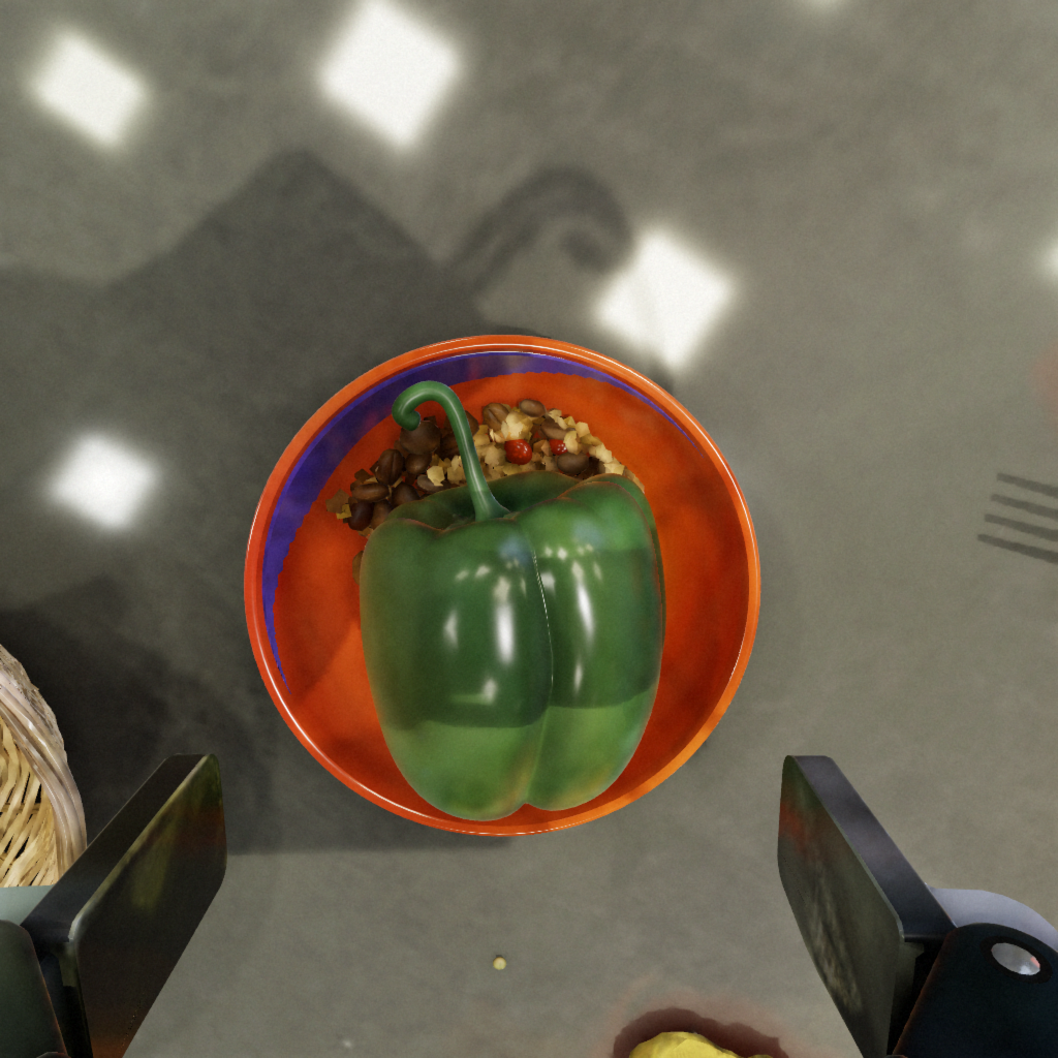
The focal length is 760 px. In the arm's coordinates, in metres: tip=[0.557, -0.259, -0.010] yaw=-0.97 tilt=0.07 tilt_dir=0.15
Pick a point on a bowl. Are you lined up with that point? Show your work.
Bowl: pixel (278, 537)
Going straight down, the gripper lands at: (504, 691)
Offset right in the picture ≈ -0.061 m
Offset up in the picture ≈ 0.024 m
Picture right, in the arm's axes = (cos(yaw), sin(yaw)) = (cos(-0.97), sin(-0.97)) = (0.565, -0.825)
Picture up, in the arm's axes = (-sin(yaw), cos(yaw)) = (0.825, 0.565)
Move = offset right · picture right + offset up · picture up = -0.061 · (0.565, -0.825) + 0.024 · (0.825, 0.565) = (-0.015, 0.064) m
Goal = tip + move = (0.557, -0.259) + (-0.015, 0.064) = (0.542, -0.195) m
Distance to move = √((-0.015)² + 0.064²) = 0.066 m
Lined up (within 0.02 m)? 0.066 ≥ 0.02, so no
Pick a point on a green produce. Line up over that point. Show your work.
Green produce: pixel (547, 564)
Going straight down, the gripper lands at: (504, 691)
Offset right in the picture ≈ 0.009 m
Offset up in the picture ≈ 0.026 m
Picture right, in the arm's axes = (cos(yaw), sin(yaw)) = (cos(-0.97), sin(-0.97)) = (0.565, -0.825)
Picture up, in the arm's axes = (-sin(yaw), cos(yaw)) = (0.825, 0.565)
Move = offset right · picture right + offset up · picture up = 0.009 · (0.565, -0.825) + 0.026 · (0.825, 0.565) = (0.027, 0.007) m
Goal = tip + move = (0.557, -0.259) + (0.027, 0.007) = (0.584, -0.252) m
Distance to move = √(0.027² + 0.007²) = 0.028 m
Lined up before the move (within 0.02 m)? 0.028 ≥ 0.02, so no
